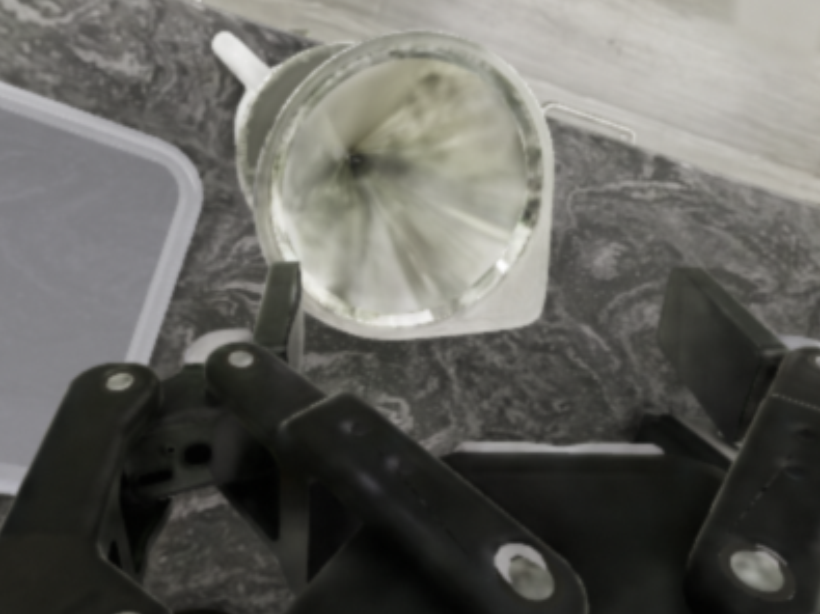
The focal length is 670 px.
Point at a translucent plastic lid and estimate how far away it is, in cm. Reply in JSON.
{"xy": [25, 291], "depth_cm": 36.7}
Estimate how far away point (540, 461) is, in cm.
9.4
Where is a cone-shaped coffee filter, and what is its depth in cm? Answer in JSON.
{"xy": [393, 183], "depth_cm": 29.1}
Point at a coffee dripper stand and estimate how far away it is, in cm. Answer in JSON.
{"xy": [264, 96], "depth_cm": 28.7}
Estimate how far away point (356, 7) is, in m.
1.238
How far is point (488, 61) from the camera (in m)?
0.225
